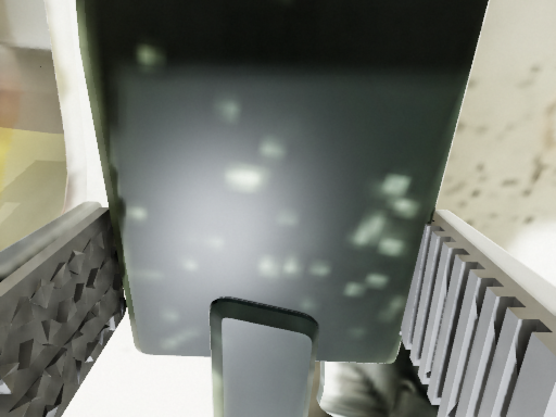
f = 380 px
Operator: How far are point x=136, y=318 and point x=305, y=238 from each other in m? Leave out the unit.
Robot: 0.04
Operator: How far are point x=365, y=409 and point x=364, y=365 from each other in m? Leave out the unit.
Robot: 0.02
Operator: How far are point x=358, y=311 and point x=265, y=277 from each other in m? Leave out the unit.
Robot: 0.02
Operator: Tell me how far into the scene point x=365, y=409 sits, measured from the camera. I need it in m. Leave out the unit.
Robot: 0.14
